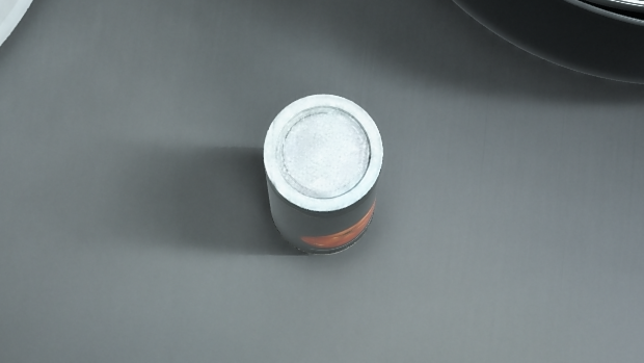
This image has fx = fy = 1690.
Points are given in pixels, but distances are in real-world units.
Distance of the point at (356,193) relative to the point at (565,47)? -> 0.102 m
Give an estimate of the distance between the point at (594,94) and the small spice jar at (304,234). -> 0.136 m
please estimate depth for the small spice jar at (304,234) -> 0.614 m
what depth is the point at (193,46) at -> 0.671 m
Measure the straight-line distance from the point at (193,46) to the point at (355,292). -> 0.117 m
